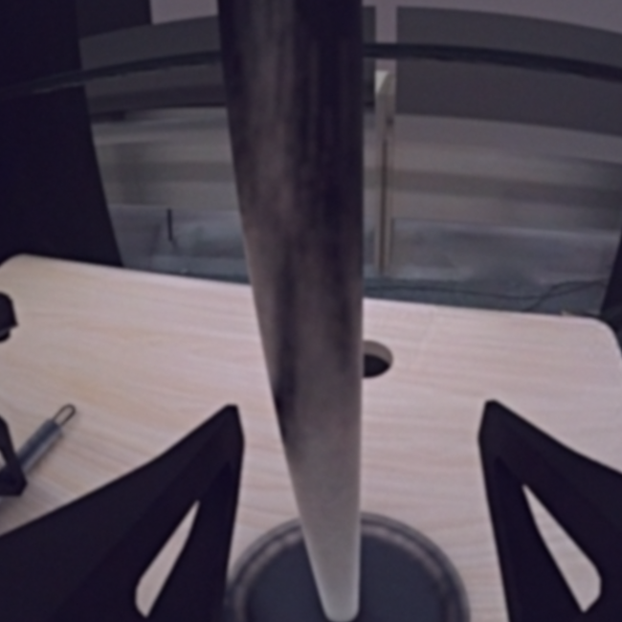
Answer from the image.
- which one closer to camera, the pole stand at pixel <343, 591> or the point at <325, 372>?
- the point at <325, 372>
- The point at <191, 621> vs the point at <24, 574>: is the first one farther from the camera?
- yes
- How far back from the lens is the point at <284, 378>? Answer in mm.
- about 71 millimeters
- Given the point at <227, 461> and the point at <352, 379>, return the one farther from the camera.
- the point at <227, 461>
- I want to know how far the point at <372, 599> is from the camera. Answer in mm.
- about 206 millimeters
